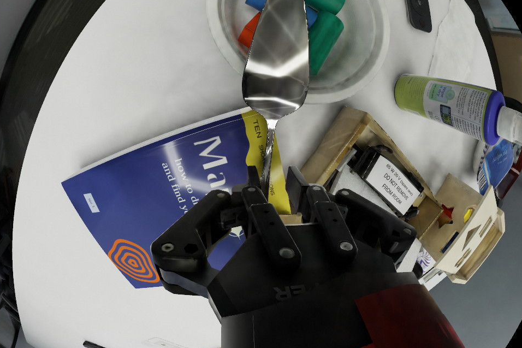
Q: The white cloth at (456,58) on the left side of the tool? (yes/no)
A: no
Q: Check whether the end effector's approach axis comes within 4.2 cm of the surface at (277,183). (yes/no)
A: yes
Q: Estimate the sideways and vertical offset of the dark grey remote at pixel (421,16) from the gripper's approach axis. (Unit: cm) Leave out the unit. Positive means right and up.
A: (21.4, 19.7)
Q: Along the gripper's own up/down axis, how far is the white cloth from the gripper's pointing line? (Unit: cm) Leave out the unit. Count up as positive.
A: 16.6
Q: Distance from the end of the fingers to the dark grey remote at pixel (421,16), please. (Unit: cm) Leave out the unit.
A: 29.7
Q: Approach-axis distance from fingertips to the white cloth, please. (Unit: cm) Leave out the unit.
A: 6.8
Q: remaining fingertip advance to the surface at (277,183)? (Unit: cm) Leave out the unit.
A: 2.0
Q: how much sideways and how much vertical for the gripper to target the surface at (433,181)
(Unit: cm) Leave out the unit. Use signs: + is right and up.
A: (32.0, -5.4)
